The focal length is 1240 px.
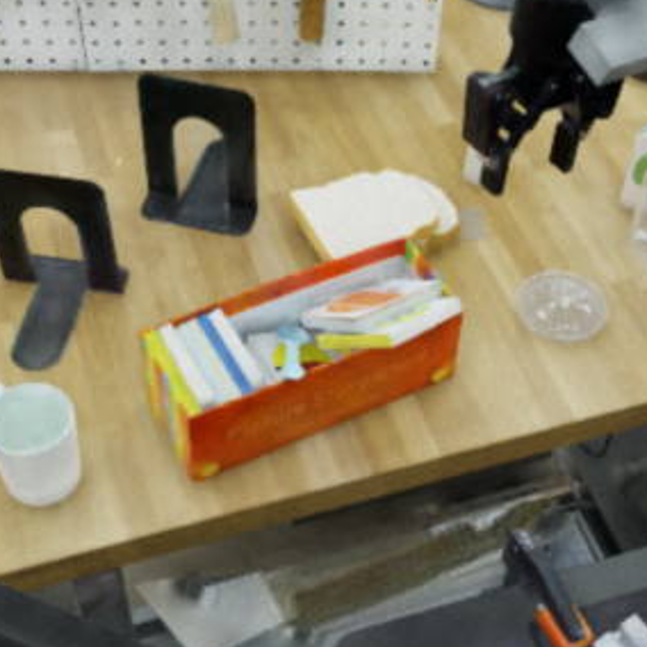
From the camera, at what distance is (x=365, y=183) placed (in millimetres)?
1284

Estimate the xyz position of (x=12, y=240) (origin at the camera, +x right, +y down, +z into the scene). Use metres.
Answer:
(-0.293, -0.078, 1.188)

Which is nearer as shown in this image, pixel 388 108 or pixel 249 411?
pixel 249 411

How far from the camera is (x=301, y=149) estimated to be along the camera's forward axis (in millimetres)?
1377

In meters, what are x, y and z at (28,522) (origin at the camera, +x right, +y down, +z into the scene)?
(-0.248, 0.168, 1.055)

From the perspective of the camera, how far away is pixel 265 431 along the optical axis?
3.531 ft

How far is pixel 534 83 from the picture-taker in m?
0.888

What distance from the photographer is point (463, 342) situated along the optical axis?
3.919 feet

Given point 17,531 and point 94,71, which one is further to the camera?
point 94,71

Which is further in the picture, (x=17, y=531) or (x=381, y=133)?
(x=381, y=133)

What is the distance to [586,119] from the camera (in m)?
0.944

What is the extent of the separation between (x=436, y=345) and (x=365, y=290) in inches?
3.63

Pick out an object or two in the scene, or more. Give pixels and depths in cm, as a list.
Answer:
- white cylindrical container (26, 436): 108.6 cm
- black bookend (3, 201): 114.7 cm
- red box (288, 420): 108.1 cm

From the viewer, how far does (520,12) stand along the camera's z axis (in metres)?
0.861

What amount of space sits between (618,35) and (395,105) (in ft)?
2.147

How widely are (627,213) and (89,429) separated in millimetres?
610

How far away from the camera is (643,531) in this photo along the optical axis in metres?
1.917

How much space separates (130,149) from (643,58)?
717 mm
